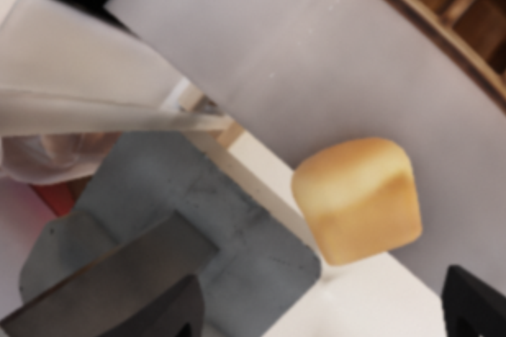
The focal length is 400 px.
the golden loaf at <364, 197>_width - 2 inches
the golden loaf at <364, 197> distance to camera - 7 inches
